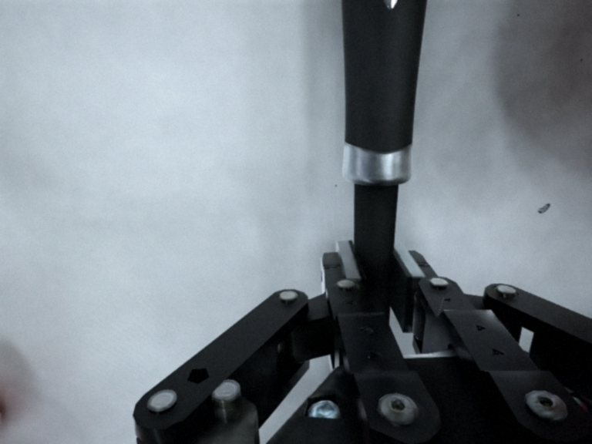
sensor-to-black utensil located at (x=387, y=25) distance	12.2 cm
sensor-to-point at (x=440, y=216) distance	18.9 cm
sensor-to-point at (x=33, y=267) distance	20.0 cm
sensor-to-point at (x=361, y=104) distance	13.1 cm
